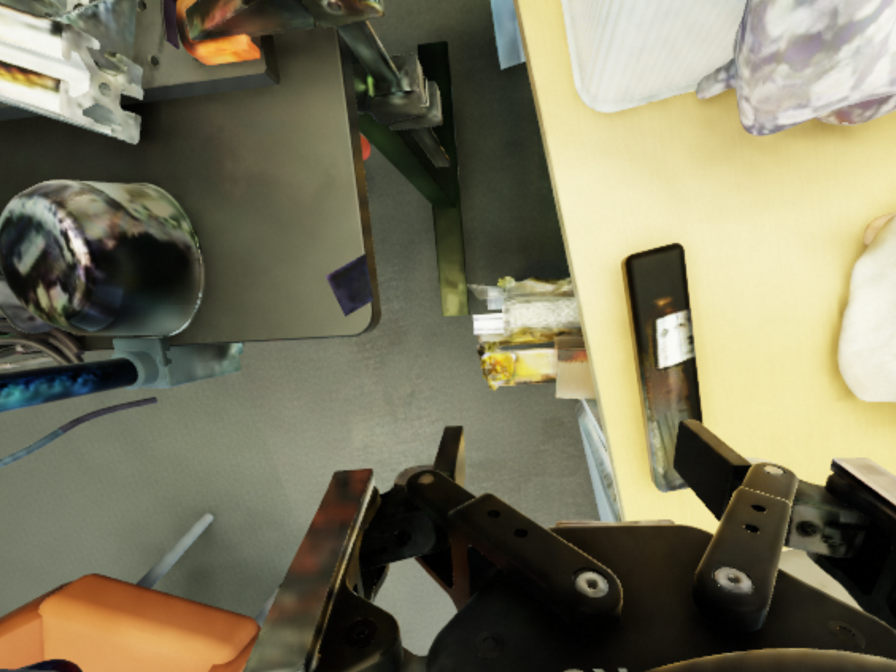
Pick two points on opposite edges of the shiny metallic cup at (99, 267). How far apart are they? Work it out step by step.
Real span ≈ 8.1 cm
Opposite edges: (98, 334), (101, 182)
Span in the image = sqrt((101 - 98)^2 + (334 - 182)^2) = 152 px
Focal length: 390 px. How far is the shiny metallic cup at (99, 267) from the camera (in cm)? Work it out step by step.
Distance = focal length * real span / span in the image = 390 * 8.1 / 152 = 20.8 cm
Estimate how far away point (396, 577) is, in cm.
127.5
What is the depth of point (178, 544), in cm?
116.8
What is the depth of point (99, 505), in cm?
131.0
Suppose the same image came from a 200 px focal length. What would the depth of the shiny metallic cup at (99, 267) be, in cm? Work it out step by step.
Distance = focal length * real span / span in the image = 200 * 8.1 / 152 = 10.7 cm
